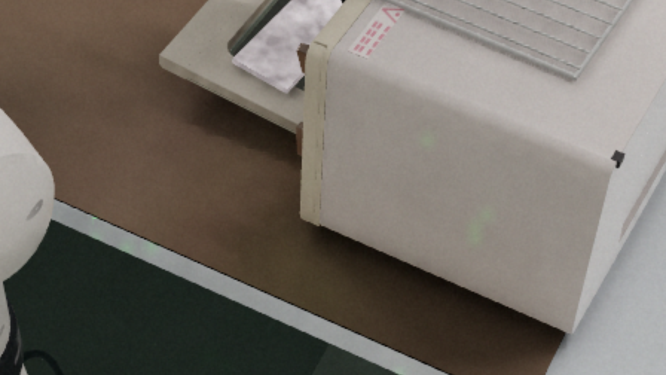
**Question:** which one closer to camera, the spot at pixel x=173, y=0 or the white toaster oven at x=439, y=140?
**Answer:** the white toaster oven at x=439, y=140

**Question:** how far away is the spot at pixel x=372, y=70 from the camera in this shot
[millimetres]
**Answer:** around 1068 millimeters

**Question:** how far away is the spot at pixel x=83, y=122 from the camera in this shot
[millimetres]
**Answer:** around 1280 millimeters

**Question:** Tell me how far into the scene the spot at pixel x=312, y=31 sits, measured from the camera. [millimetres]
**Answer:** around 1299 millimeters

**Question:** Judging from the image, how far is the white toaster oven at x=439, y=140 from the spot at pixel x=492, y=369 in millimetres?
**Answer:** around 174 millimeters

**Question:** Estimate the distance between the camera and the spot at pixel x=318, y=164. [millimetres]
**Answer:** around 1151 millimeters

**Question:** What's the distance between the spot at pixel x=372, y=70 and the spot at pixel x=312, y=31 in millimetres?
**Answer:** around 239 millimeters

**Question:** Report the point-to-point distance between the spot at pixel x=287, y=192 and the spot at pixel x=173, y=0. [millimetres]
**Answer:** around 234 millimeters

